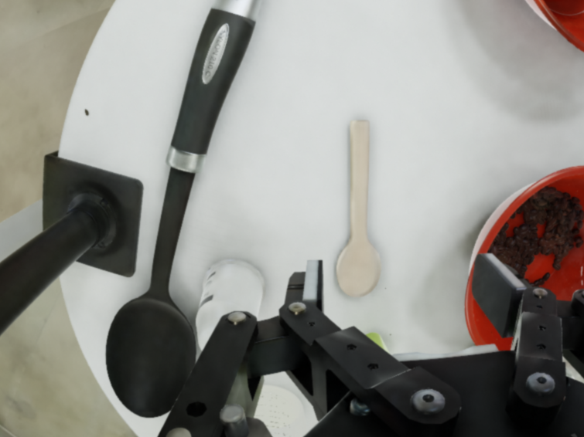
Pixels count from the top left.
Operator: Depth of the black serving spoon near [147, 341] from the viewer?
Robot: Estimated at 11.6 inches.
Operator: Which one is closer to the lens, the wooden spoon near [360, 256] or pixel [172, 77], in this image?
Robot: Pixel [172, 77] is in front.
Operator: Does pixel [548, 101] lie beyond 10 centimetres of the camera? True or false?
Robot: True
